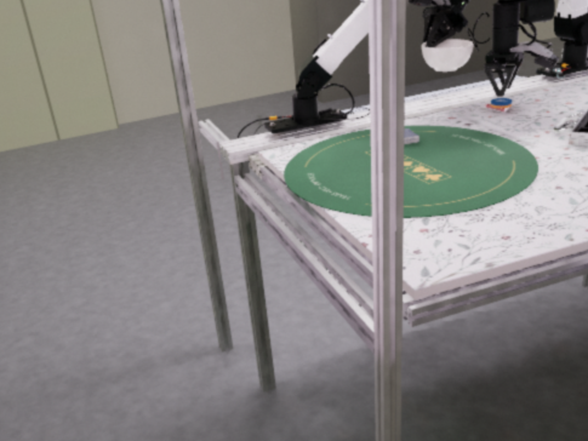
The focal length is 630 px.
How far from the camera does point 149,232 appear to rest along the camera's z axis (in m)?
2.90

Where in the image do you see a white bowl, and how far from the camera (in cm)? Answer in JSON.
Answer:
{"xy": [457, 57], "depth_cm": 150.8}

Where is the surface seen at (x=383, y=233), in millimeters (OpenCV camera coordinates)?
(112, 17, 806)

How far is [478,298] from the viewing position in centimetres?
92.8

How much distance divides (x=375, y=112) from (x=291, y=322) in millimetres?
1485

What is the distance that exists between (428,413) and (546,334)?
52.5 cm

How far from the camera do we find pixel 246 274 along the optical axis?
1683 millimetres

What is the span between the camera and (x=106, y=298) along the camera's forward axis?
2396mm

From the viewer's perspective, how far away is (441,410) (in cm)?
172.9

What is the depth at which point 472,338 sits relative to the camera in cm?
200.4

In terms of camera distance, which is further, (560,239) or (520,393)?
(520,393)

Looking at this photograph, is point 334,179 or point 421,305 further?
point 334,179

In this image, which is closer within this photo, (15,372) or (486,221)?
(486,221)

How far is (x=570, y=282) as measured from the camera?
2.25 metres

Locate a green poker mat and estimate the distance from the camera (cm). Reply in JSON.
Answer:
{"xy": [446, 183], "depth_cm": 120.8}

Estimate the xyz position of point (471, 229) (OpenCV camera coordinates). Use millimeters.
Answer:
(284, 16, 1040)

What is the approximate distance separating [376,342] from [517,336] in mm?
1247

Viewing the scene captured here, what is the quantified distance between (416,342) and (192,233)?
1.24 m

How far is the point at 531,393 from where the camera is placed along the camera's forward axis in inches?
69.49
